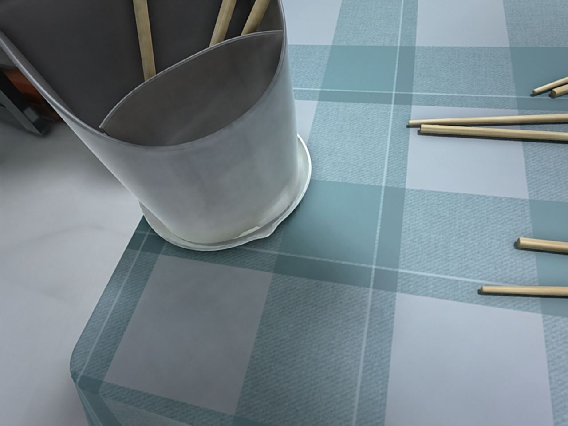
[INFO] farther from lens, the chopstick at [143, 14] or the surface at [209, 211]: the surface at [209, 211]
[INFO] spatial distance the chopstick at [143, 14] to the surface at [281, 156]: 9.1 centimeters
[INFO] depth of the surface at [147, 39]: 17.3 centimeters
